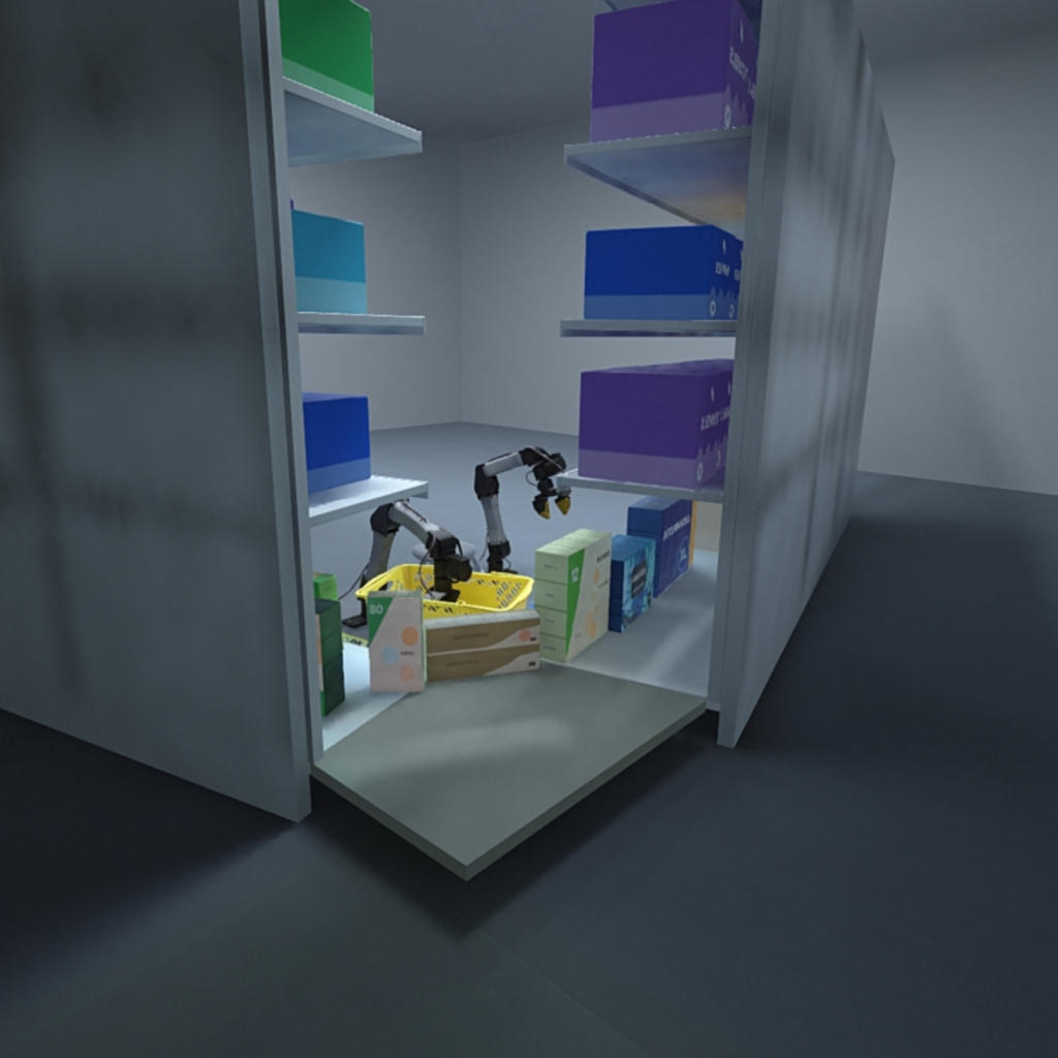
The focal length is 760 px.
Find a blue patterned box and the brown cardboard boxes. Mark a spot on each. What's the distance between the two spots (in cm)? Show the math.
Blue patterned box: at (632, 596), depth: about 228.1 cm
Brown cardboard boxes: at (491, 643), depth: about 193.1 cm
Offset across the image: about 41.7 cm
Depth offset = 228.1 - 193.1 = 35.0 cm
Total distance = sqrt(offset across the image^2 + depth offset^2) = sqrt(41.7^2 + 35.0^2) = 54.4 cm
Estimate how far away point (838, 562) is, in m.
3.368
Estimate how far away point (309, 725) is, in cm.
152.3
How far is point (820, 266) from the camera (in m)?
2.085
